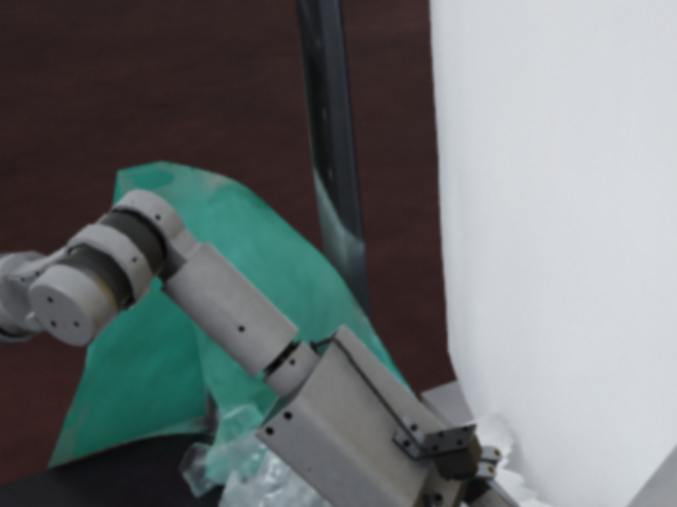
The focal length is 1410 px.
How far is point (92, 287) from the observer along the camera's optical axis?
0.77 metres

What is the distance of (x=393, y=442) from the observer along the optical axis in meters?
0.83

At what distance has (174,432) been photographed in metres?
1.29

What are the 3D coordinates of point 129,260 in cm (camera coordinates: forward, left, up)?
(79.0, 11.7, -0.4)

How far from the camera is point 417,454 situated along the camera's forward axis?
2.737 feet

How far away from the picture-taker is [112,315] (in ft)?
2.58

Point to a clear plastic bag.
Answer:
(274, 481)

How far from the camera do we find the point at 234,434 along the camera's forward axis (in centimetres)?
122.3

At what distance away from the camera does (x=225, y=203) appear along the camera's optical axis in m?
1.22

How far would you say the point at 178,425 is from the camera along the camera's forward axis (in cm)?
130.4
